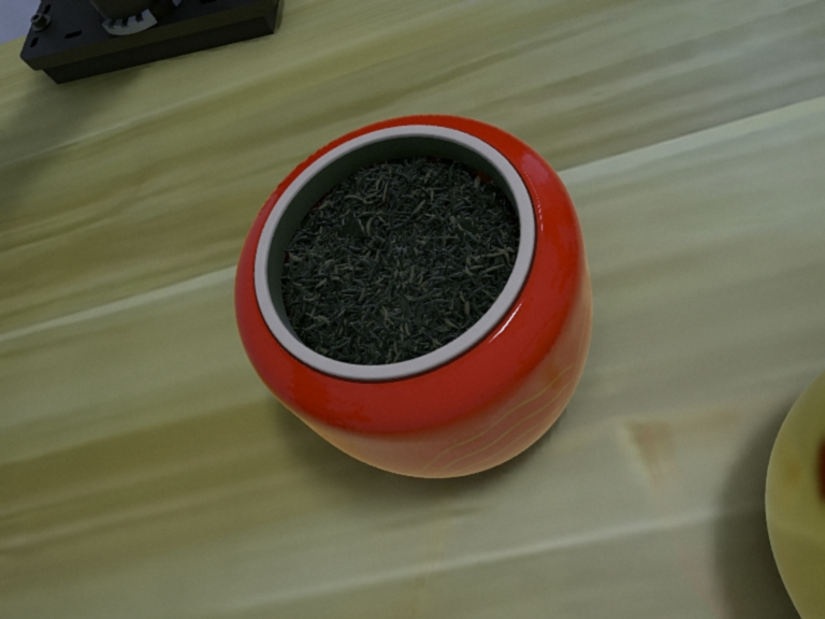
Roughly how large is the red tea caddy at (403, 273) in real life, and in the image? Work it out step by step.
Actual size ~ 12.8 cm
Edges: (287, 175), (564, 408)
Size in pixels = sqrt((564 - 287)**2 + (408 - 175)**2) = 362 px
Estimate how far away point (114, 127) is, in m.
0.421
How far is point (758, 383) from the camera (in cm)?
24.3
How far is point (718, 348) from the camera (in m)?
0.253
